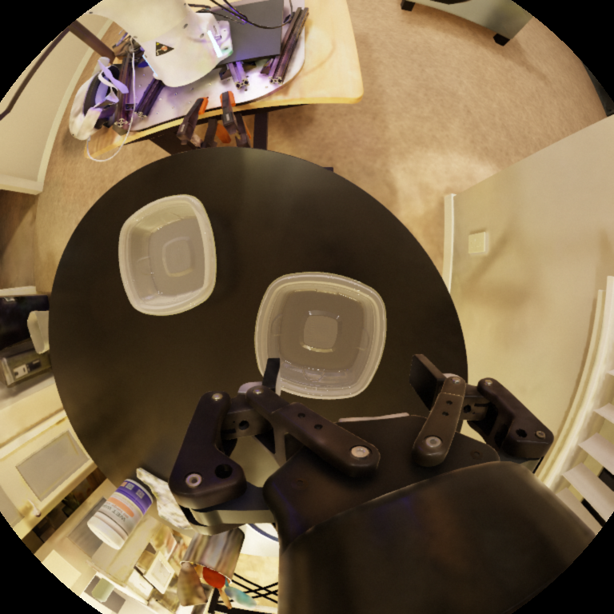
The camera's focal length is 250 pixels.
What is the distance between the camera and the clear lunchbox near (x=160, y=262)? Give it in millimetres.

382

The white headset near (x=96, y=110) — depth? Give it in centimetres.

27.8

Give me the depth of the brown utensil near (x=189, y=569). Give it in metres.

0.290

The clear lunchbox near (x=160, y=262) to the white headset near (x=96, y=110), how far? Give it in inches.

15.3

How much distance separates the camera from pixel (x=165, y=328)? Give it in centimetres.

40.6

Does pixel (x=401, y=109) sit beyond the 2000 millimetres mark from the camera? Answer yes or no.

no

